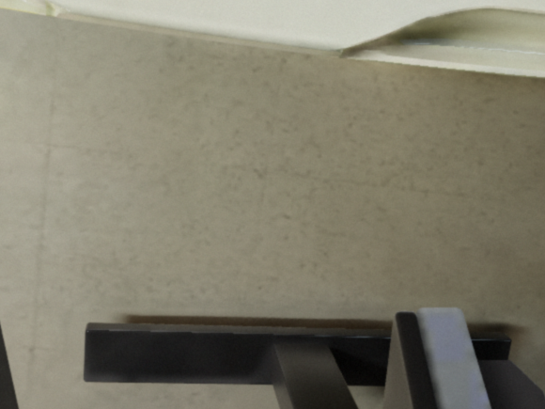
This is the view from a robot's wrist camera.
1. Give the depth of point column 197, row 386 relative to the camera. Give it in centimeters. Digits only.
122.5
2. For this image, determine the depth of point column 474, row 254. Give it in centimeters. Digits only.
123.5
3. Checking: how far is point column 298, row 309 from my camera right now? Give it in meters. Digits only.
1.217
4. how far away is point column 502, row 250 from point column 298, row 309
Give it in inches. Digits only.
12.9
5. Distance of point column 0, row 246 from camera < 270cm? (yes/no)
Yes
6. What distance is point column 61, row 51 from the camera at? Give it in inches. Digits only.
42.5
